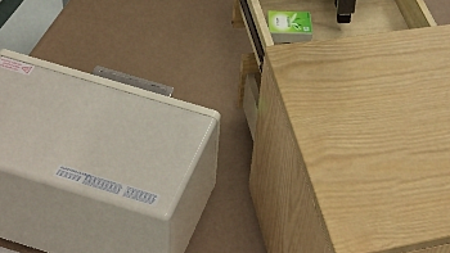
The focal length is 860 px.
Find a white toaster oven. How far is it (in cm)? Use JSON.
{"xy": [53, 145], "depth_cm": 120.3}
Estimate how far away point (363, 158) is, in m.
1.101
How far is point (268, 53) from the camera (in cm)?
121.6
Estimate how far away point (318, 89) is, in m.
1.178
